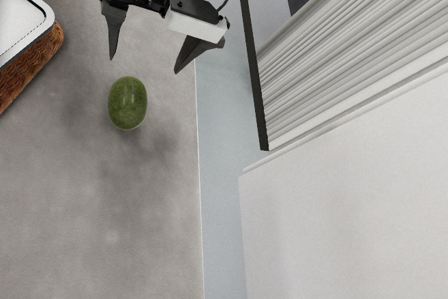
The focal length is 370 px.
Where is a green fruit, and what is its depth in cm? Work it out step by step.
Pixel: (125, 97)
Endpoints: (127, 75), (127, 130)
Apparent size = 130 − 75 = 55 px
Real size ≈ 8.0 cm
Distance from the camera = focal length × real size / apparent size = 370 × 8.0 / 55 = 53.8 cm
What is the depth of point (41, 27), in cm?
47.2
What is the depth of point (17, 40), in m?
0.453
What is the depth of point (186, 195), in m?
0.557
